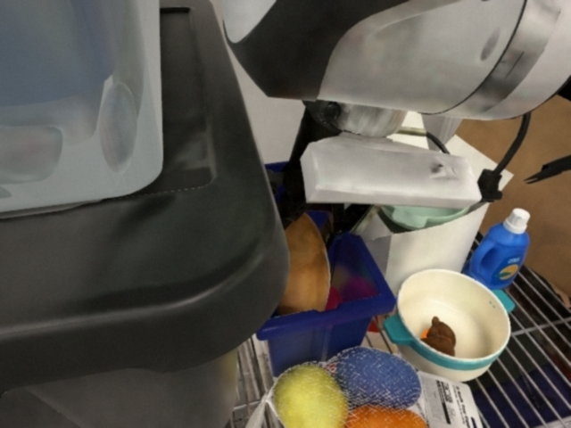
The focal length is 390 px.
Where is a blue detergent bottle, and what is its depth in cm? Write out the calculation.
Pixel: (499, 267)
Endpoints: (484, 235), (523, 262)
Apparent size = √((523 − 484)² + (262 − 235)²) = 47 px
True size ≈ 6.0 cm
Distance = focal length × true size / apparent size = 390 × 6.0 / 47 = 49.8 cm
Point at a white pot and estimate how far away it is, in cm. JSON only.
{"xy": [462, 307], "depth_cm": 51.8}
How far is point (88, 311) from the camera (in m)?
0.176
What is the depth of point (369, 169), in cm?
26.8
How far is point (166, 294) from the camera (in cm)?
18.3
